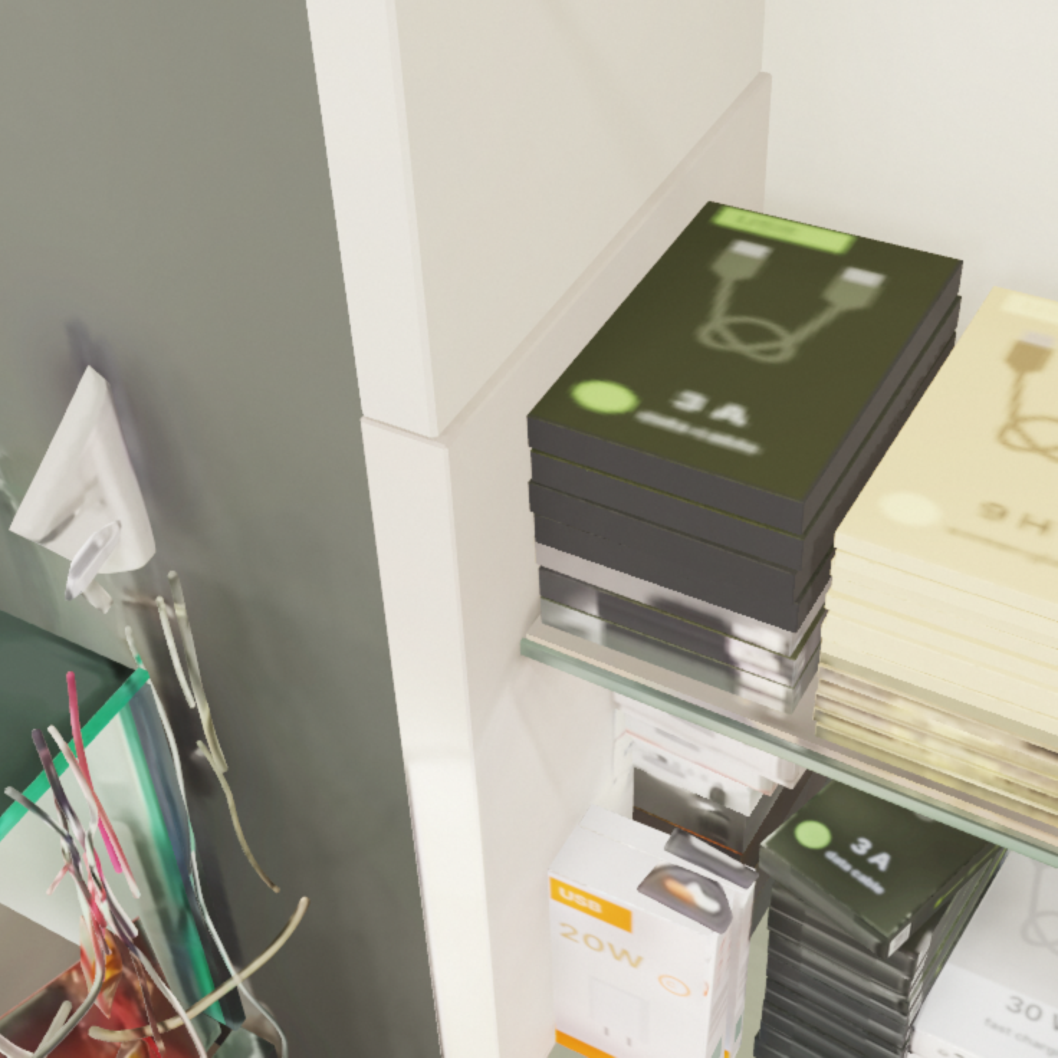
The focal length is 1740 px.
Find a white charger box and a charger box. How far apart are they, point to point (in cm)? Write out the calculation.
White charger box: pixel (627, 956), depth ≈ 86.1 cm
Charger box: pixel (719, 868), depth ≈ 83.7 cm
Gap across the image ≈ 6.3 cm
Depth gap = 86.1 - 83.7 = 2.4 cm
Straight-line distance = √(gap across the image² + depth gap²) = √(6.3² + 2.4²) = 6.7 cm
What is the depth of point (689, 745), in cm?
86.4
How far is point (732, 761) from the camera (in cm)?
82.5
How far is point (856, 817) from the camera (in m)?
0.836
